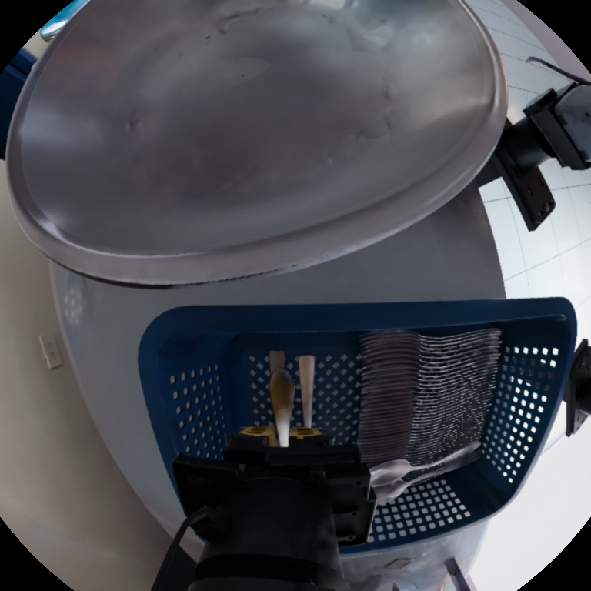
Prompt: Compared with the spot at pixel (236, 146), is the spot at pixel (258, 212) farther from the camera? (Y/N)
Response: N

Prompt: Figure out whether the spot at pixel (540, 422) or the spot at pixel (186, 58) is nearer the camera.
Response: the spot at pixel (540, 422)

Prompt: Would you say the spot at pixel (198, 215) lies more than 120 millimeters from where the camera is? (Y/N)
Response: Y

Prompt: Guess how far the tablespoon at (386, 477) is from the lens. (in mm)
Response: 221 millimeters

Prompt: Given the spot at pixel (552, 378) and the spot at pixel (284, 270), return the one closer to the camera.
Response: the spot at pixel (284, 270)

